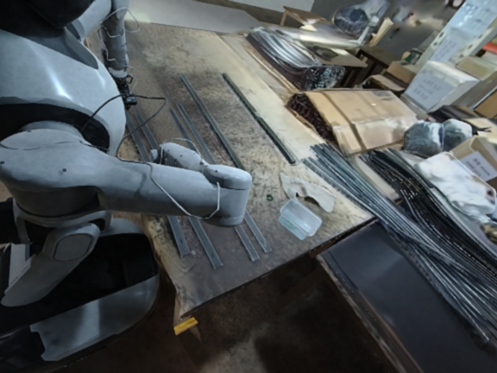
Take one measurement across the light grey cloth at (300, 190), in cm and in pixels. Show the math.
True span ≈ 29.3 cm
Opposite edges: (282, 183), (333, 203)
Apparent span = √((333 - 282)² + (203 - 183)²) = 55 px
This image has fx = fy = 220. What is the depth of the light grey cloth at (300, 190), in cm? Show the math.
Distance from the camera = focal length × true span / apparent span = 220 × 29.3 / 55 = 117.2 cm
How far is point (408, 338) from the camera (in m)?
0.829
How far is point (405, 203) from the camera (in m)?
1.358
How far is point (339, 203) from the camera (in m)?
1.190
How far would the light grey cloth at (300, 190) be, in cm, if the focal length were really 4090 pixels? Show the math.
Distance from the camera = focal length × true span / apparent span = 4090 × 29.3 / 55 = 2178.9 cm
